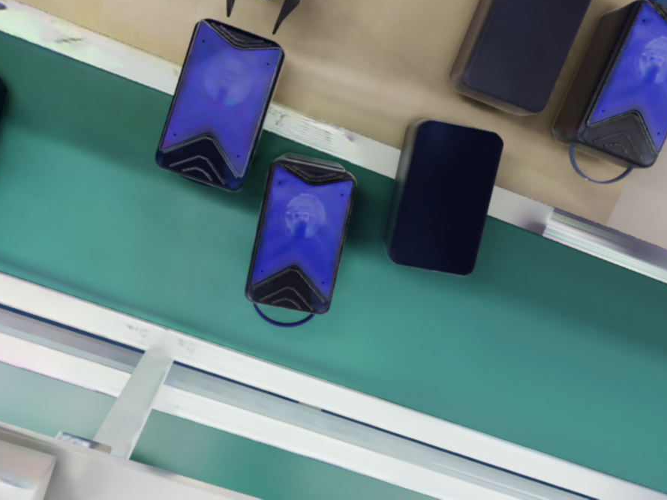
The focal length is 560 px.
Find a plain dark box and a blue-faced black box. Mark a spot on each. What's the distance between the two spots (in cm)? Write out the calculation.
Plain dark box: pixel (520, 65), depth ≈ 83.1 cm
Blue-faced black box: pixel (225, 117), depth ≈ 81.8 cm
Difference in the image plane ≈ 44.5 cm
Depth difference = 83.1 - 81.8 = 1.3 cm
Straight-line distance = √(difference in the image plane² + depth difference²) = √(44.5² + 1.3²) = 44.5 cm
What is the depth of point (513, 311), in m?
1.006
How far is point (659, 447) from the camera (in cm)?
106.8
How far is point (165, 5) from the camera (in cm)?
88.8
